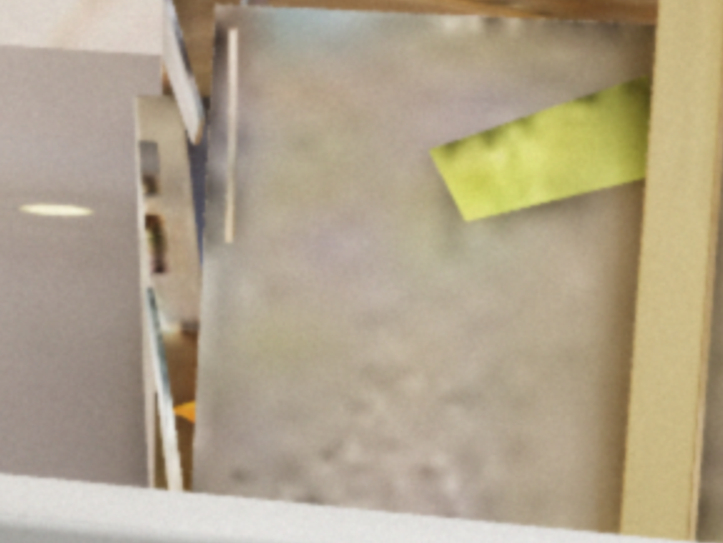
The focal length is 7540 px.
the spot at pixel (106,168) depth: 327 centimeters
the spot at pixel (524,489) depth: 259 centimeters
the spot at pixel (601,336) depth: 259 centimeters
